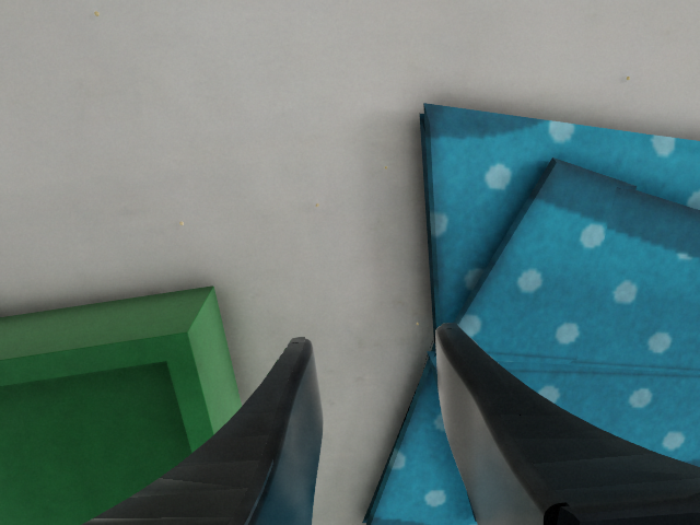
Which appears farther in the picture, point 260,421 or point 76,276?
point 76,276

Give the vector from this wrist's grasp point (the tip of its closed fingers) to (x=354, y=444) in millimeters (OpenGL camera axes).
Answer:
(-4, -50, -83)

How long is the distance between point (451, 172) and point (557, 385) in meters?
0.090

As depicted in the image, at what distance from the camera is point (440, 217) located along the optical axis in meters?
0.170

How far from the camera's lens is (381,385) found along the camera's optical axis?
19.9 cm

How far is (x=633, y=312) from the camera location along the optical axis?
0.181 metres

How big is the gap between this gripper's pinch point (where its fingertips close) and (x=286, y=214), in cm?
7.3

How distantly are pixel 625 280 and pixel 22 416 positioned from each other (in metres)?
0.223

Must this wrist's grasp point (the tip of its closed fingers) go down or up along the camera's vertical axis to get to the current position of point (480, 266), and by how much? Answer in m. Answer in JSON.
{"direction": "up", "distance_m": 0.023}

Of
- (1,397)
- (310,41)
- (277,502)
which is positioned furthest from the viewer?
(1,397)

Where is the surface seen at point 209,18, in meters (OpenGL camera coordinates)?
(-0.043, 0.075, -0.157)

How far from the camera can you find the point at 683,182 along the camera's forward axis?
0.565 feet

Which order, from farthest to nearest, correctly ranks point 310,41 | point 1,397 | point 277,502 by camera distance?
point 1,397 → point 310,41 → point 277,502

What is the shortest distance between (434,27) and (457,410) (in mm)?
120

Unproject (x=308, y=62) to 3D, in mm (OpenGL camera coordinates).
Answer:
(-13, 64, -162)

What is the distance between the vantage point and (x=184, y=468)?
0.073 meters

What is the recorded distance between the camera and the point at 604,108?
17.2 centimetres

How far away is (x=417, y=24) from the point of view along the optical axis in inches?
6.33

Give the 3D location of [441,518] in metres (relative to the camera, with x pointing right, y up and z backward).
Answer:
(0.038, -0.105, -0.209)

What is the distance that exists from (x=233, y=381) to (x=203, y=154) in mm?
83

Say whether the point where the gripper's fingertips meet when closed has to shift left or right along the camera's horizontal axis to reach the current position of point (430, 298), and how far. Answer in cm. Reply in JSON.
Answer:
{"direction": "right", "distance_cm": 2.3}

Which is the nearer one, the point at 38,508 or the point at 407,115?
the point at 407,115

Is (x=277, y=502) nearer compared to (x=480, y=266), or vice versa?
(x=277, y=502)

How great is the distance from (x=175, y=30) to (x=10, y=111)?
59 millimetres

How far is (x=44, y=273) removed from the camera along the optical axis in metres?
0.177

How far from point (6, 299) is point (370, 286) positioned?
12.9 centimetres

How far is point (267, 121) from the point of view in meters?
0.167
